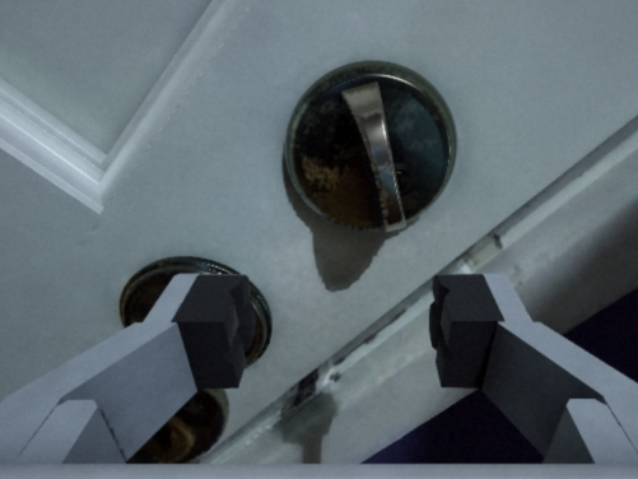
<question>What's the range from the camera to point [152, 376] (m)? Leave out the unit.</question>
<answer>0.072</answer>
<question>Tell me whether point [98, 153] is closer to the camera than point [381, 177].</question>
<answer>Nope</answer>
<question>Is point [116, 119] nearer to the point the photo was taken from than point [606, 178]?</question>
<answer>Nope</answer>
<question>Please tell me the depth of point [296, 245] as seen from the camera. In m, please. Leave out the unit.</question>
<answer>0.171</answer>
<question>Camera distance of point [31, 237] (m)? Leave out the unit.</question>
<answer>0.180</answer>
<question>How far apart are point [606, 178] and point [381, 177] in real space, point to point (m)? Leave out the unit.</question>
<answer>0.093</answer>
